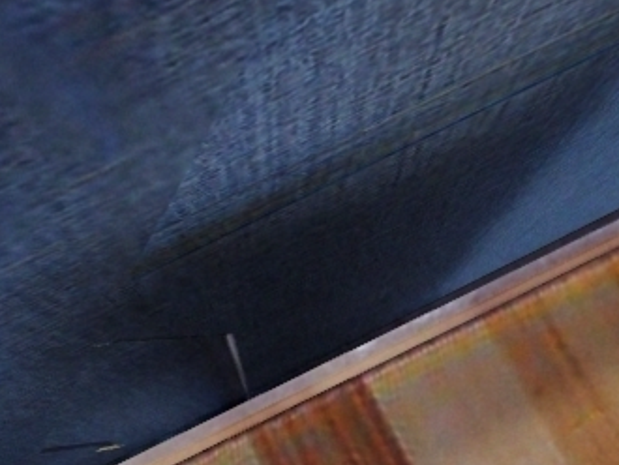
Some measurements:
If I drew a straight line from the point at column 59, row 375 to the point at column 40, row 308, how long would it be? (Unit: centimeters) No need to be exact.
9
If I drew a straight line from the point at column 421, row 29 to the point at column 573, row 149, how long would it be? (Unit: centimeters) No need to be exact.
23
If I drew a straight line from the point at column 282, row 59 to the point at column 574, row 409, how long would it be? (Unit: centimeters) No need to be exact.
10
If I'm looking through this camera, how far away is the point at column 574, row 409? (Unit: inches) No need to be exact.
7
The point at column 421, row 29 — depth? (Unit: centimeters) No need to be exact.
18
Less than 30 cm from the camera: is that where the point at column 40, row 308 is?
yes
